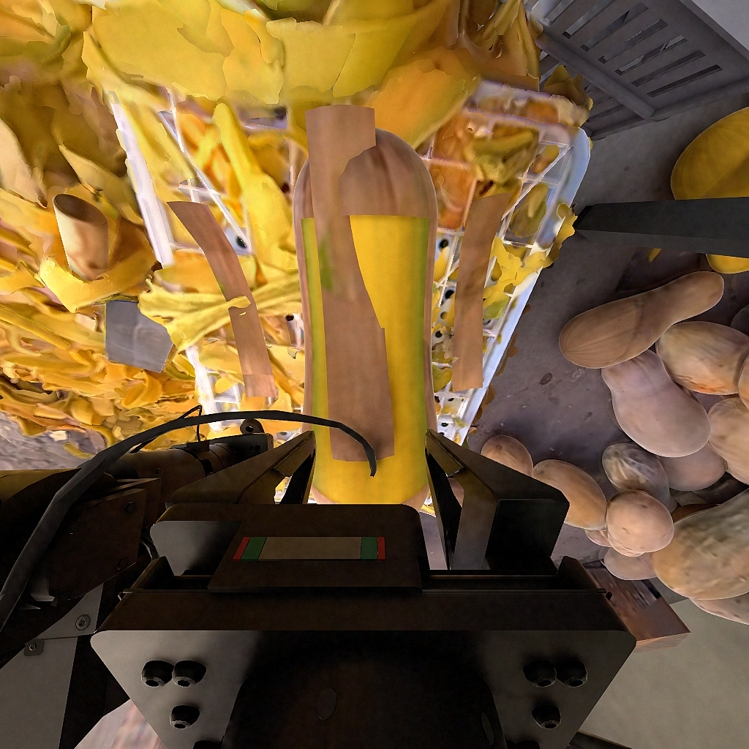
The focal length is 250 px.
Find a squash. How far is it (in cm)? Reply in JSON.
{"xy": [608, 323], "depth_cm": 45.8}
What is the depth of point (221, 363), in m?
0.275
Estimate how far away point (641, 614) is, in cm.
104.6
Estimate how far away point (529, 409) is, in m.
0.695
